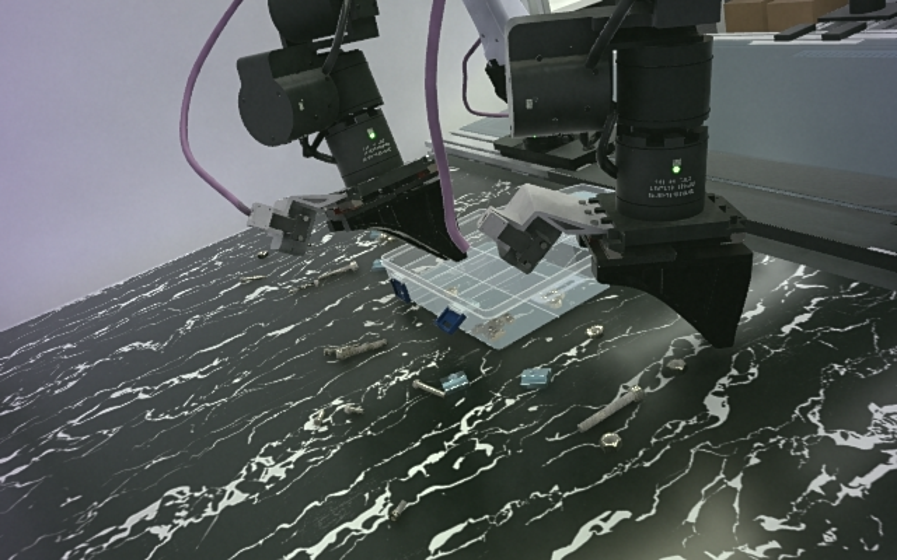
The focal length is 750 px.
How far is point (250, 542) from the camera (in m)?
0.486
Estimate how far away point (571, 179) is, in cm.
93.5
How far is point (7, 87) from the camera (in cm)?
101.1
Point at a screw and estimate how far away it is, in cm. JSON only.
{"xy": [637, 394], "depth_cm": 50.4}
